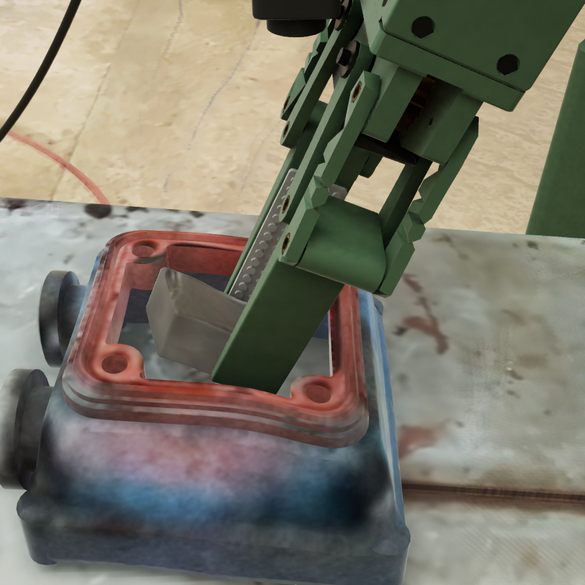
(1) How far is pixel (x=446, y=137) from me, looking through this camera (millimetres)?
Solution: 219 mm
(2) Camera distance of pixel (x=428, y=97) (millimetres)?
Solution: 230 mm
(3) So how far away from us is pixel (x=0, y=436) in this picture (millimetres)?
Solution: 281 mm
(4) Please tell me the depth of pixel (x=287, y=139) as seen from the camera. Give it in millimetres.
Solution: 289 mm
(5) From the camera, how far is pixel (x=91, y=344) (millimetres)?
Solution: 287 mm
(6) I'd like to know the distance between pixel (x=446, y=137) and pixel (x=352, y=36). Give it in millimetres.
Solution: 61 mm
